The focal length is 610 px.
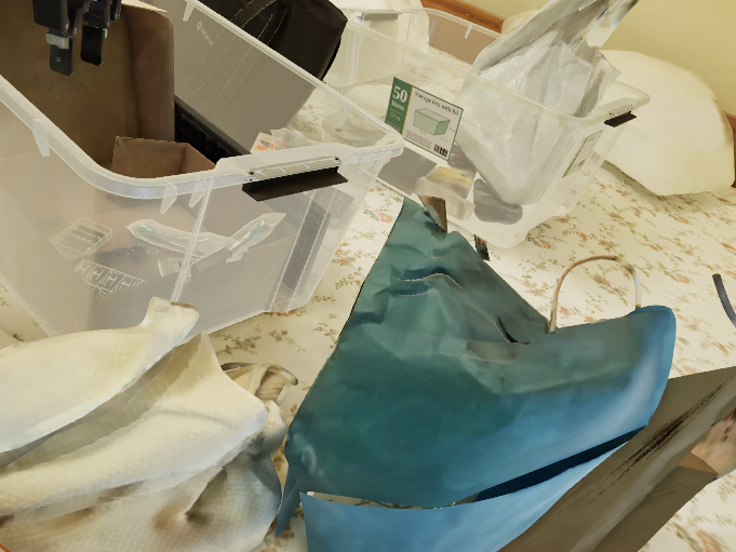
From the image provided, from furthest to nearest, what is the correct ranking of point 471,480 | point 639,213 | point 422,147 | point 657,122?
point 657,122
point 639,213
point 422,147
point 471,480

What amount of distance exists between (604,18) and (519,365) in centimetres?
87.2

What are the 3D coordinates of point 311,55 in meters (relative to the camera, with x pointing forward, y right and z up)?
(1.013, -0.093, 0.366)

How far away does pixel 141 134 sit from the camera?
94.5 centimetres

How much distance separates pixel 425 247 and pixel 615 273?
2.578ft

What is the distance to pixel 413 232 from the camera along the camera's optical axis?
55.5 cm

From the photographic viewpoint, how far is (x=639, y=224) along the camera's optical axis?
1.442 metres

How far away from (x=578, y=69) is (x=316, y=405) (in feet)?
2.949

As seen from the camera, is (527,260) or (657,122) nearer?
(527,260)

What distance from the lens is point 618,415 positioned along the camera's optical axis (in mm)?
390

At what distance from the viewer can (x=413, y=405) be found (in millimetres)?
386

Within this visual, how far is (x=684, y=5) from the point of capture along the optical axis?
1.915m

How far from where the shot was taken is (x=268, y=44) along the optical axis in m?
1.065

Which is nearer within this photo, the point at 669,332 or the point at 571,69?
the point at 669,332

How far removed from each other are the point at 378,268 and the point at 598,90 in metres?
0.787

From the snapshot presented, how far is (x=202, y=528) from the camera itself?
0.477 metres

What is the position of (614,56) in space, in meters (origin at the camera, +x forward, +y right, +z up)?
(1.792, 0.721, 0.642)
